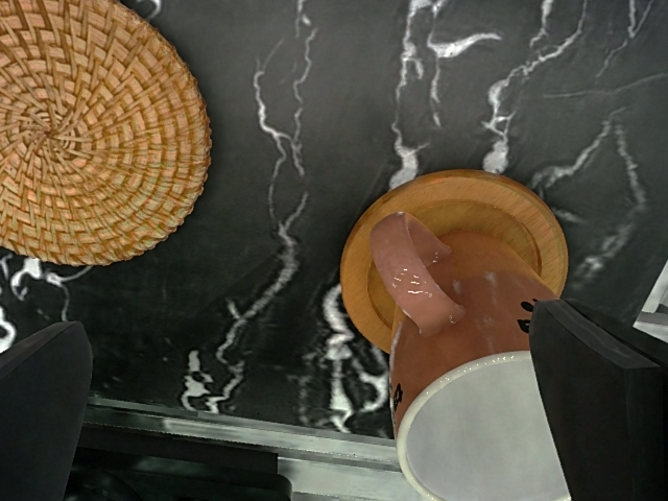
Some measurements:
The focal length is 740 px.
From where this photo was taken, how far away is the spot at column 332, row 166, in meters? About 0.276 m
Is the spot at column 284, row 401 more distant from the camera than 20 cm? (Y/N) Y
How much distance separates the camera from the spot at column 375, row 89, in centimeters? About 26.1 cm
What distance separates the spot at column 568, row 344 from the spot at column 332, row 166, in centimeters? About 16.0 cm
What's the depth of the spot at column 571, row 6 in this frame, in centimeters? About 24.9 cm
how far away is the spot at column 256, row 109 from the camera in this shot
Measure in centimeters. About 26.3 cm
